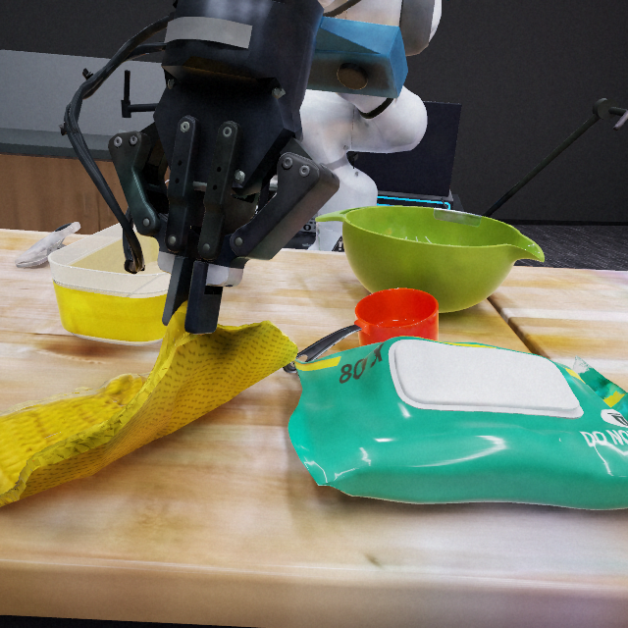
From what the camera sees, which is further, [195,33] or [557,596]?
[557,596]

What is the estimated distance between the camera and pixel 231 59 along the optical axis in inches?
10.73

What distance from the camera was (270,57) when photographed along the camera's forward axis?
277 mm

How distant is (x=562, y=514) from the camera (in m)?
0.35

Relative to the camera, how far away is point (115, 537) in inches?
12.03

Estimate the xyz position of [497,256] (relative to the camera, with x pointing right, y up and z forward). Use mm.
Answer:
(175, 55, 573)

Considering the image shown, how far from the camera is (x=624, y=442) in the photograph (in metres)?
0.34

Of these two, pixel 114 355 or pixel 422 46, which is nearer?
pixel 114 355

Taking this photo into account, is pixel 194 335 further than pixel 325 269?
No

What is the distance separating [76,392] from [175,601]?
0.18 m

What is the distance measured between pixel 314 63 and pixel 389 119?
2.190 ft

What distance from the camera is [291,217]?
0.947 ft

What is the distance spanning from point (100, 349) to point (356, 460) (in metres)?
0.28

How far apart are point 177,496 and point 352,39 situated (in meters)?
0.28

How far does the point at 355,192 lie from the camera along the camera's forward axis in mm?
1072

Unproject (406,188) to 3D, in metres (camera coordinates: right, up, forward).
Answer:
(0.255, 0.343, 1.642)

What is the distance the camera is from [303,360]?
51.3 cm

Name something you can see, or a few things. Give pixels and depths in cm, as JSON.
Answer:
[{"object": "yellow cloth", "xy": [183, 365], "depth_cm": 33.2}, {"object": "green bowl", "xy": [417, 244], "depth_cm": 55.9}]
